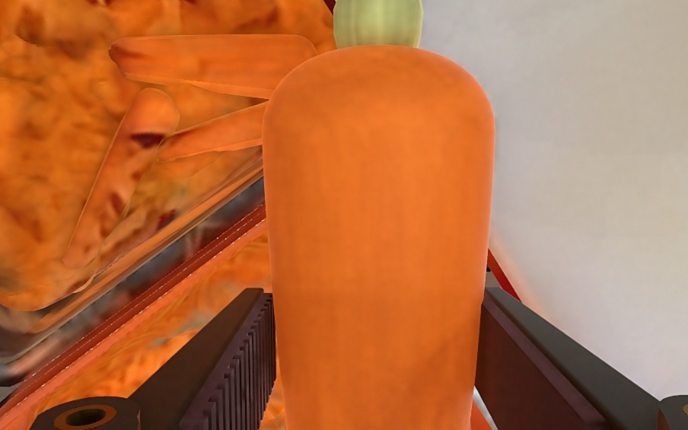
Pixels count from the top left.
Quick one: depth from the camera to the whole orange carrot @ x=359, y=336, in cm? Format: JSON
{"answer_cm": 11.4}
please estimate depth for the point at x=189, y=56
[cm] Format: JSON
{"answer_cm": 37.7}
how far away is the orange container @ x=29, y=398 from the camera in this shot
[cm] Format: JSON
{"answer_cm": 27.5}
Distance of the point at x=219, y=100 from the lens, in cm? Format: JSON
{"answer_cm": 40.3}
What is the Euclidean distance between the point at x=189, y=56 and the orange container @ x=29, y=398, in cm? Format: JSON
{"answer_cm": 22.1}
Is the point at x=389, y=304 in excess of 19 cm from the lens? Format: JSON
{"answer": false}
